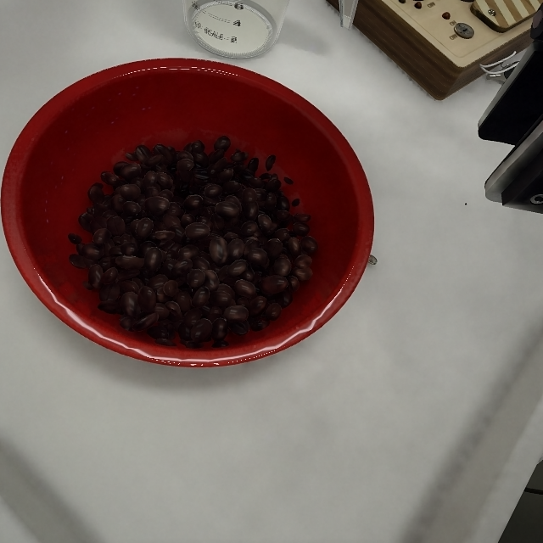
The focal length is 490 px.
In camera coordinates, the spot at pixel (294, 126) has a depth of 10 in.
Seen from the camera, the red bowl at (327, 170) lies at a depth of 10 in.
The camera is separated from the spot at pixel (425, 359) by 10 in.
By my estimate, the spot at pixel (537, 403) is 9 in from the camera.
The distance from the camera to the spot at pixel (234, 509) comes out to 9 in.
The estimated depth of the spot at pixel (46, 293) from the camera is 7 in.
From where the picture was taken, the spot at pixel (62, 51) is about 12 in away.
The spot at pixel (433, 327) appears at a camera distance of 11 in.
